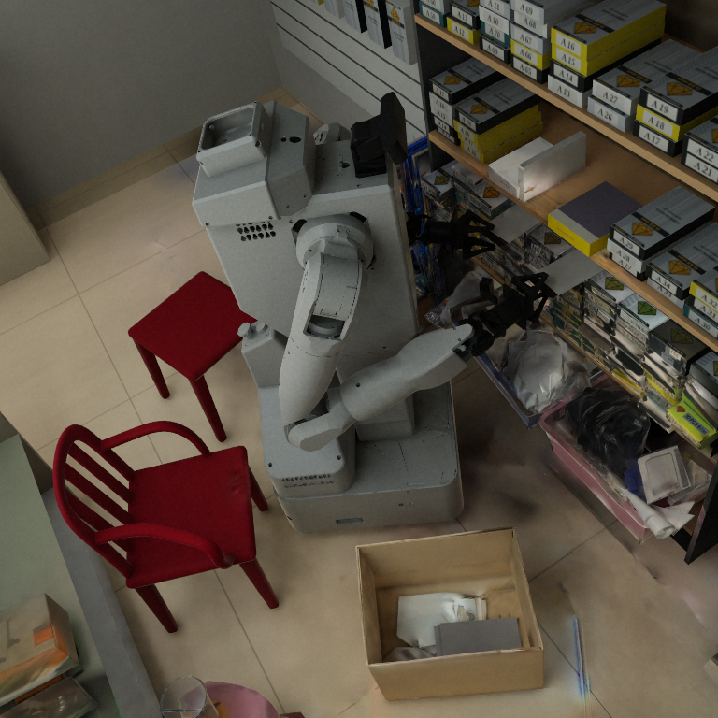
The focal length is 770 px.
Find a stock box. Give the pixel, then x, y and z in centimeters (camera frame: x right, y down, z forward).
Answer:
(595,27), at (42.6, -59.9, 139.8)

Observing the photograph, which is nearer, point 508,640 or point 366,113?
point 508,640

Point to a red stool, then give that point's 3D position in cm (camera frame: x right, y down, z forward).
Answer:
[206,335], at (-46.8, -7.3, 236.9)

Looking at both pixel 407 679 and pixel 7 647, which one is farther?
pixel 407 679

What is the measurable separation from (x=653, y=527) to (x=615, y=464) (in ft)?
0.636

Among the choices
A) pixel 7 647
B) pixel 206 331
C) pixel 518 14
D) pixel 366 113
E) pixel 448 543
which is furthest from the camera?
pixel 366 113

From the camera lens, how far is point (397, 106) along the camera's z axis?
148.8cm

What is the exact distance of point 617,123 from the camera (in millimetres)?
1391

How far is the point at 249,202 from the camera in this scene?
1.436 meters

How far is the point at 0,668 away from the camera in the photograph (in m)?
1.571

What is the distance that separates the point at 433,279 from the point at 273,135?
1072mm

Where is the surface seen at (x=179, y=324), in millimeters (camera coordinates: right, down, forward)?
(-559, -107, 2418)

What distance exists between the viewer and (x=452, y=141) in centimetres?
199.1

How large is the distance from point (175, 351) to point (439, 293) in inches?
33.60

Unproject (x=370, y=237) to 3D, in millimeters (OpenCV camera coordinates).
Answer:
(23, -242, 1547)

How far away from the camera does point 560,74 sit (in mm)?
1465

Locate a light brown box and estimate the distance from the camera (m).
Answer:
[497,566], 2.033 m

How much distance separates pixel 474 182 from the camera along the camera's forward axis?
1.961 m

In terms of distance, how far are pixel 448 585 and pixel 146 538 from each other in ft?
2.633

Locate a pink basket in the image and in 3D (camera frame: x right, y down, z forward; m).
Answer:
(616, 502), at (0.608, 0.339, 1.828)

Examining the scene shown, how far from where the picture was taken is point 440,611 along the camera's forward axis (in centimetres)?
201.8
